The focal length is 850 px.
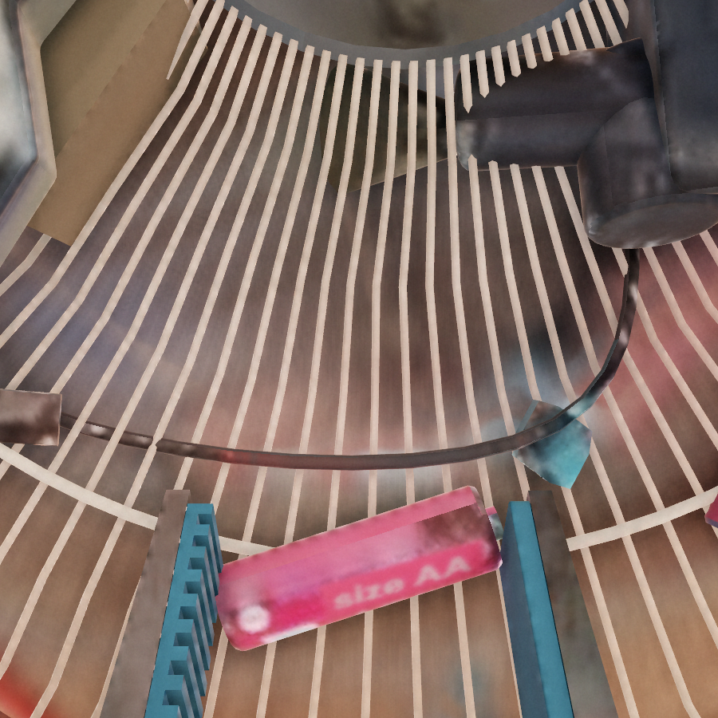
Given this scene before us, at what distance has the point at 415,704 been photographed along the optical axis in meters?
0.14

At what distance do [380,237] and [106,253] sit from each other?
0.157ft

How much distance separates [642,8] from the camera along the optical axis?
131mm

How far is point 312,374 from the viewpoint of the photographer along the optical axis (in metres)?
0.15

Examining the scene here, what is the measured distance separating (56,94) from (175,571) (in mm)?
72

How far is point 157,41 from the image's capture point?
0.13 m

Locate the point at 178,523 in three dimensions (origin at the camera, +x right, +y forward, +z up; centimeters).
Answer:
(-2.6, 12.4, -2.4)

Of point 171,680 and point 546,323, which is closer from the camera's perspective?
point 171,680

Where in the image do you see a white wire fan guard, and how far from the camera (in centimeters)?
(323, 15), 13.1 centimeters

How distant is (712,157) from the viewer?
126 mm

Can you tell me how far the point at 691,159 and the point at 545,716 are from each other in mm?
81

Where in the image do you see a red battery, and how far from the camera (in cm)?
(361, 580), 13.0 cm

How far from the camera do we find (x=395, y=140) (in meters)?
0.14

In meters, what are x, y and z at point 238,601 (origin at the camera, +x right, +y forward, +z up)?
(-0.019, 0.131, -0.037)

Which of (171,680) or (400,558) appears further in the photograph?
(400,558)

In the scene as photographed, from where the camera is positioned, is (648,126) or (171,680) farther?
(648,126)

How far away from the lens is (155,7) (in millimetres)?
126

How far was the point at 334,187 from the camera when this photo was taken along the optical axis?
0.15 m

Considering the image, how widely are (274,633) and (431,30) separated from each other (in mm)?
97
